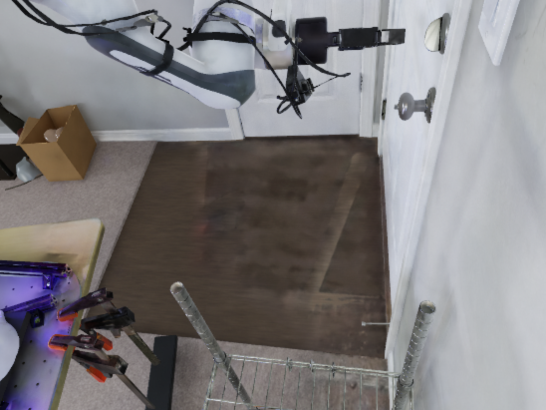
distance from the spot at pixel (x=154, y=146) to the open carton @ (x=57, y=153) is roughly 0.50 m
In the depth comparison of the wire rack @ (x=220, y=361) and the open carton @ (x=57, y=153), the closer one is the wire rack.
Checking the spot at pixel (x=280, y=343) against the spot at pixel (x=458, y=396), the one with less depth is the spot at pixel (x=458, y=396).
The distance between the camera and the spot at pixel (x=457, y=261) comes out to 0.58 m.
